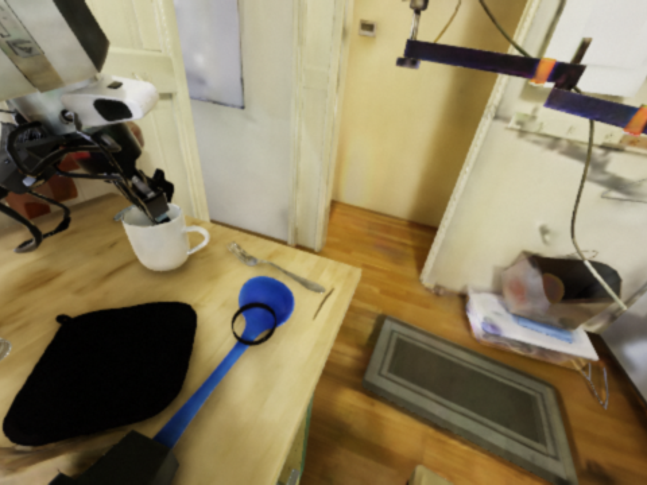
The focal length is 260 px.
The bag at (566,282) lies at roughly 1.43 m from the camera.
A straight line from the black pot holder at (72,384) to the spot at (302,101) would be 1.62 m long.
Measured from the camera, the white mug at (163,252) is 0.46 m away.
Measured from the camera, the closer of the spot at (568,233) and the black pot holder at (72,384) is the black pot holder at (72,384).
